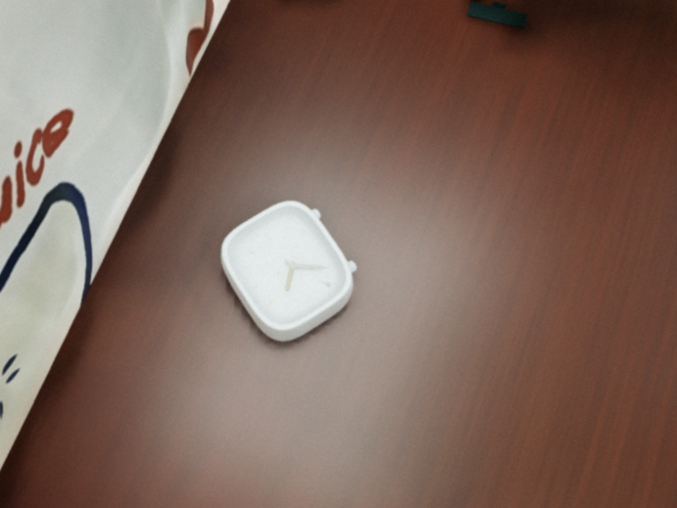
The 3D distance between the small white square clock @ (292,299) and the point at (373,139) comes to 16.3 centimetres.
Of the small white square clock @ (292,299) and the dark teal battery cover @ (499,10), the one in front from the camera's view is the small white square clock.
The point at (627,255) appears at a camera distance of 57.2 centimetres.
Looking at the point at (145,60) and the point at (373,139), the camera sits closer to the point at (145,60).
From the point at (663,232) to the dark teal battery cover @ (499,10) it is 24.4 centimetres.
